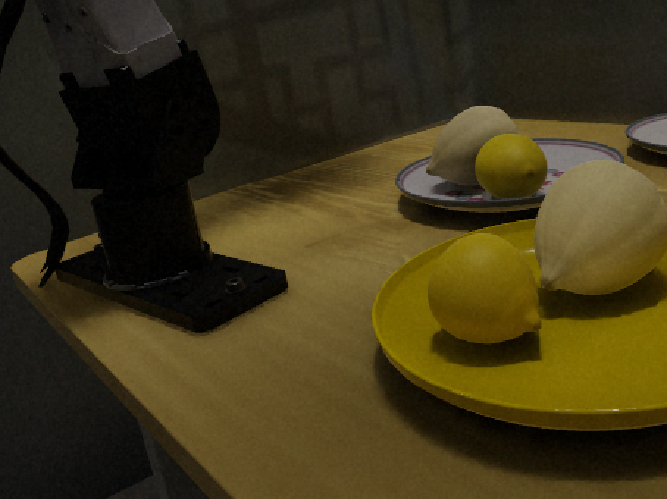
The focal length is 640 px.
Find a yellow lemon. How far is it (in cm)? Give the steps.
Pixel: (485, 266)
Edge pixels: (467, 236), (494, 343)
Span in the image = sqrt((494 - 467)^2 + (343 - 236)^2) = 110 px
True span: about 5.1 cm
Depth = focal length * true span / span in the image = 640 * 5.1 / 110 = 29.7 cm
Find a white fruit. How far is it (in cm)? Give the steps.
Pixel: (613, 225)
Edge pixels: (601, 159), (601, 294)
Span in the image = 294 - 159 = 135 px
True span: about 6.9 cm
Depth = focal length * true span / span in the image = 640 * 6.9 / 135 = 32.7 cm
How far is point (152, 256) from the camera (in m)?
0.413
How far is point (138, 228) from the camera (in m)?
0.407
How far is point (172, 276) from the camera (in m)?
0.422
